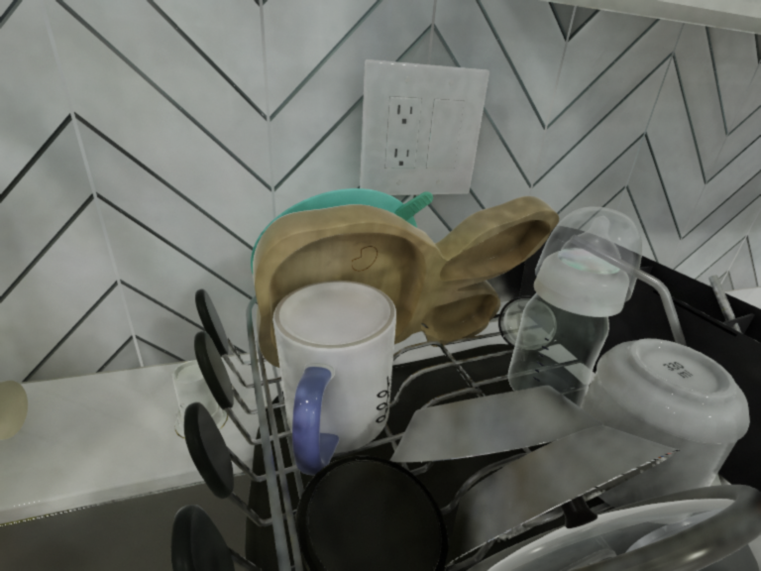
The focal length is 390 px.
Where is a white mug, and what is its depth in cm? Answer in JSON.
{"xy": [354, 389], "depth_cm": 24.9}
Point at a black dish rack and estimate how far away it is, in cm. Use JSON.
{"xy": [279, 511], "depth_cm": 17.2}
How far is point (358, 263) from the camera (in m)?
0.299
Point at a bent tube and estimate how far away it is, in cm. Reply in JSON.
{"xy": [666, 292], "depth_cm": 26.2}
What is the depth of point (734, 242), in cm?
64.1
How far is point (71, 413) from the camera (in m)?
0.366
